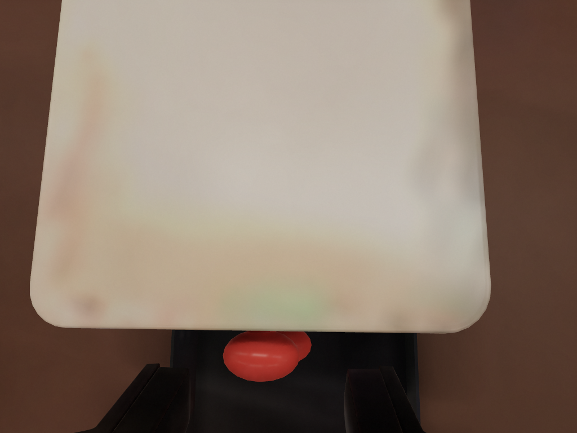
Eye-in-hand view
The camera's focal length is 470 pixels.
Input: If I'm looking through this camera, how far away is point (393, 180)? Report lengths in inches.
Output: Approx. 5.3 in.
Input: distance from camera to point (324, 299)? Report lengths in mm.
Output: Approx. 132 mm.
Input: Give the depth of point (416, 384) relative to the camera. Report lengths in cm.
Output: Approx. 22.3 cm.
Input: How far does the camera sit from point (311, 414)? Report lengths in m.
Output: Approx. 0.262 m.
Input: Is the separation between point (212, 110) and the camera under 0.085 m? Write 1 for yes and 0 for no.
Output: 0
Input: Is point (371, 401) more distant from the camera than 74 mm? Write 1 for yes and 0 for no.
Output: 1
